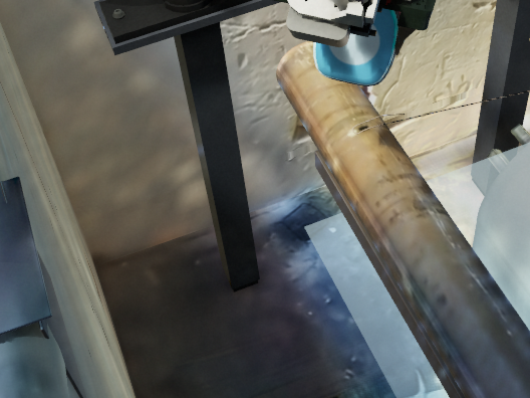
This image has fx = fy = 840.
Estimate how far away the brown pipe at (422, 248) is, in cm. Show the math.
Physical size ≈ 7.5 cm
Edge pixels: (390, 271), (456, 225)
Size in the image = √((456 - 390)² + (271 - 225)²) = 80 px
Distance = focal length · physical size / size in the image = 840 · 7.5 / 80 = 78.8 cm
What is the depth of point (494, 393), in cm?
67.3
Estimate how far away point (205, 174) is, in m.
1.292
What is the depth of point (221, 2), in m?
1.017
